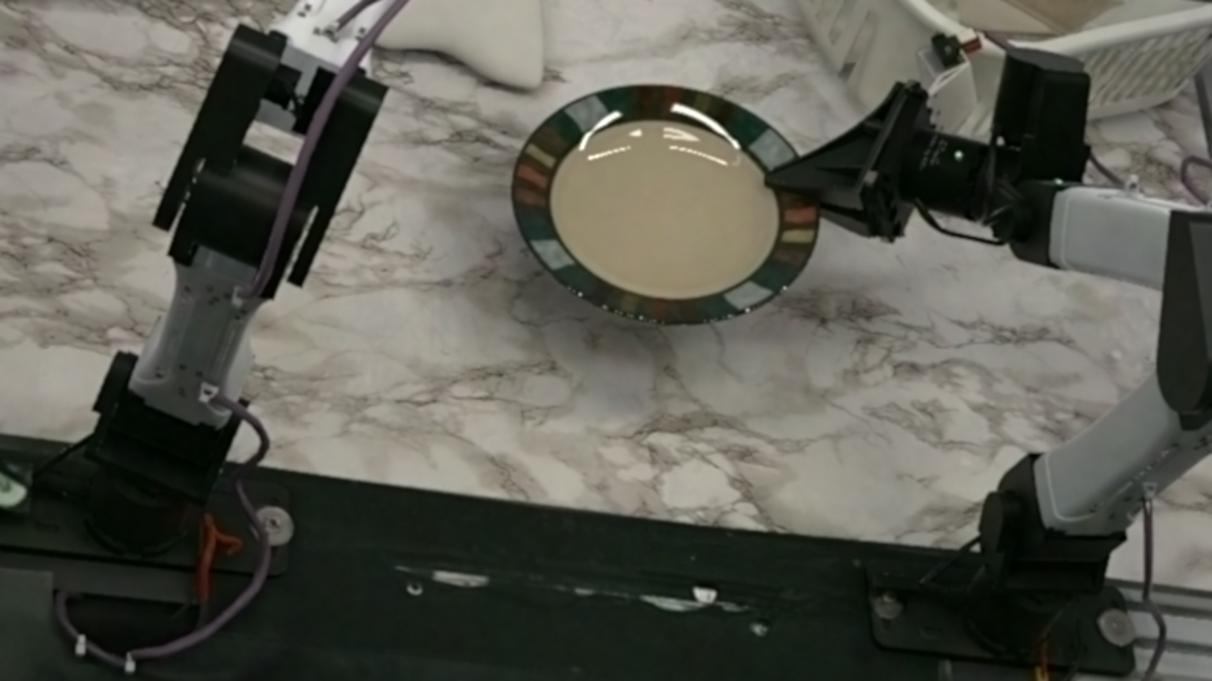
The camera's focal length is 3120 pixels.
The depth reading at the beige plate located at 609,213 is 7.3 ft.
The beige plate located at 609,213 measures 0.7 ft across.
